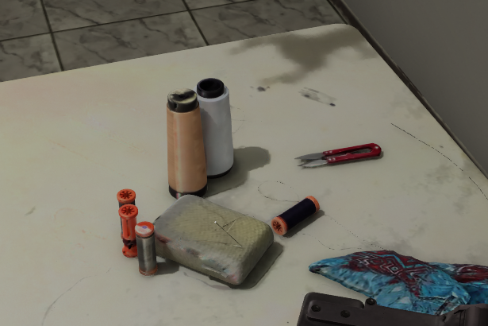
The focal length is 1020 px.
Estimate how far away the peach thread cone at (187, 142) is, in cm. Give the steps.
Actual span ≈ 4.0 cm
Endpoints: (167, 144), (203, 141)
Apparent span = sqrt((203 - 167)^2 + (144 - 141)^2) = 36 px
Distance from the camera = focal length * actual span / apparent span = 1020 * 4.0 / 36 = 113.3 cm
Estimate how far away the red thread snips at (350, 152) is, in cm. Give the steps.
Actual span ≈ 8.7 cm
Endpoints: (310, 159), (381, 148)
Apparent span = sqrt((381 - 310)^2 + (159 - 148)^2) = 72 px
Distance from the camera = focal length * actual span / apparent span = 1020 * 8.7 / 72 = 123.2 cm
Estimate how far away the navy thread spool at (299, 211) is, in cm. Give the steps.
Actual span ≈ 6.0 cm
Endpoints: (273, 229), (317, 200)
Apparent span = sqrt((317 - 273)^2 + (229 - 200)^2) = 53 px
Distance from the camera = focal length * actual span / apparent span = 1020 * 6.0 / 53 = 115.5 cm
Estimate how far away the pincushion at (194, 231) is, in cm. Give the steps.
Actual span ≈ 11.9 cm
Endpoints: (158, 217), (261, 258)
Apparent span = sqrt((261 - 158)^2 + (258 - 217)^2) = 111 px
Distance from the camera = focal length * actual span / apparent span = 1020 * 11.9 / 111 = 109.4 cm
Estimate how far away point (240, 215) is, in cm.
107.6
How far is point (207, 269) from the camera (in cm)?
104.4
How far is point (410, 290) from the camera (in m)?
1.00
